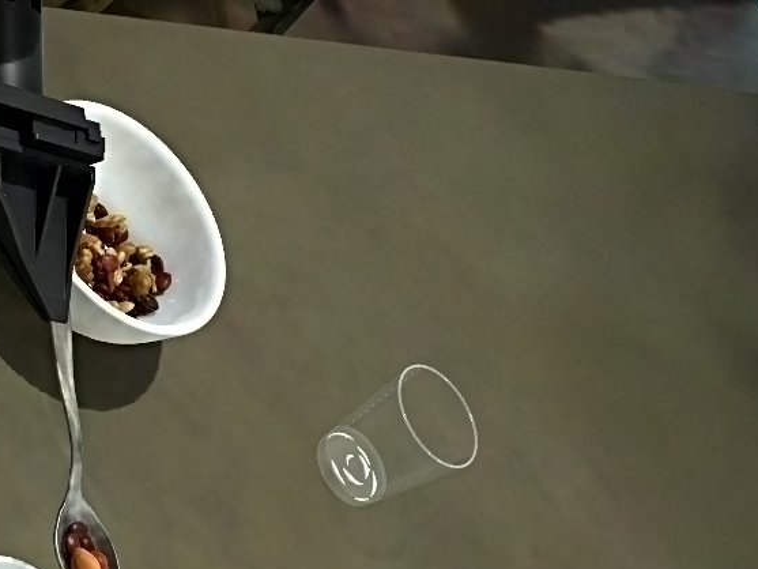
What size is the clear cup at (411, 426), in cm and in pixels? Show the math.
Real span ~ 10.8 cm
Edge pixels: (318, 463), (466, 405)
Span in the image = sqrt((466 - 318)**2 + (463 - 405)**2) = 159 px
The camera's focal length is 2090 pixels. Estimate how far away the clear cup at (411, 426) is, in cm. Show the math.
Depth = focal length * real span / span in the image = 2090 * 10.8 / 159 = 142.0 cm
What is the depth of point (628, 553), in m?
1.659
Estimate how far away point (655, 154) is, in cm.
200.0
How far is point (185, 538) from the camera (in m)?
1.307
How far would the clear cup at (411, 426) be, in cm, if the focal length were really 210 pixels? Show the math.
Depth = focal length * real span / span in the image = 210 * 10.8 / 159 = 14.3 cm
